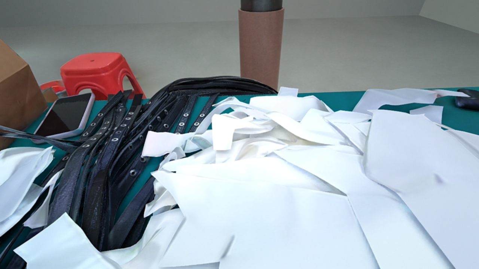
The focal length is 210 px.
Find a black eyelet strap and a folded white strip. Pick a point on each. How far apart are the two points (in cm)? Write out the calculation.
Black eyelet strap: pixel (69, 188), depth ≈ 24.4 cm
Folded white strip: pixel (225, 136), depth ≈ 24.3 cm
Difference across the image ≈ 18.7 cm
Depth difference = 24.4 - 24.3 = 0.1 cm
Straight-line distance = √(difference across the image² + depth difference²) = √(18.7² + 0.1²) = 18.7 cm
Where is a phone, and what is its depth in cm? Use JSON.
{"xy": [60, 126], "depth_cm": 41.3}
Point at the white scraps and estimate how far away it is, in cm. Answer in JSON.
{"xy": [21, 160], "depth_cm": 28.1}
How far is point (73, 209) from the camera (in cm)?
23.1
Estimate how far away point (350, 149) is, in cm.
22.0
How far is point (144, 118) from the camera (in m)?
0.414
